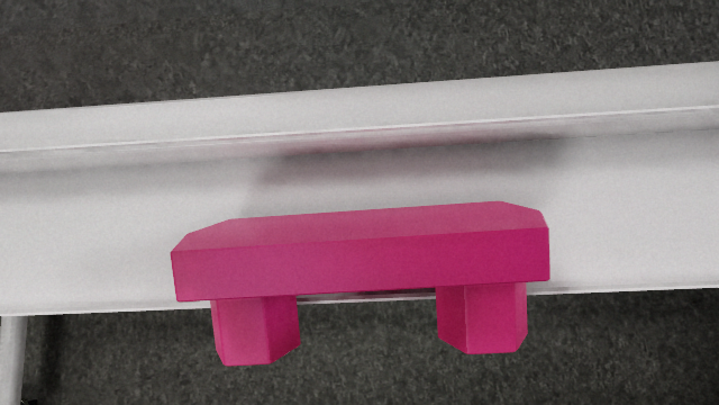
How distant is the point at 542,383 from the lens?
81.9 centimetres

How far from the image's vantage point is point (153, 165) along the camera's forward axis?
241 mm

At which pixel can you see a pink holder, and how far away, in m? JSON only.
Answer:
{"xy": [467, 273], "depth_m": 0.157}

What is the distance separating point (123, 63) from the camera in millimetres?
1007

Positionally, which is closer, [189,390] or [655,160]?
[655,160]

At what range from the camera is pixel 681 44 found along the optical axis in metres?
0.932

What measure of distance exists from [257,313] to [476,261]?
86 millimetres

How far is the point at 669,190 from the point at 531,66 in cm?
79.8

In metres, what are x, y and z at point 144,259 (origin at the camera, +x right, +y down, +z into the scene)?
(-0.106, 0.028, 0.231)

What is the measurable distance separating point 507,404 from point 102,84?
3.362 feet

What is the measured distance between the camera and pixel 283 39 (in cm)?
99.3

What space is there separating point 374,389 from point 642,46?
2.782 feet

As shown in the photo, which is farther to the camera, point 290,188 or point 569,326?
point 569,326

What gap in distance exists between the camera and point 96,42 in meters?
1.023

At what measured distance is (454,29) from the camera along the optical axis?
97.2 cm

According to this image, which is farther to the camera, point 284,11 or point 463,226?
point 284,11

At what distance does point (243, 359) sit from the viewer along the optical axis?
18.5 centimetres

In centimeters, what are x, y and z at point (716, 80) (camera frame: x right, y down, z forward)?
(15.8, -5.4, 20.7)
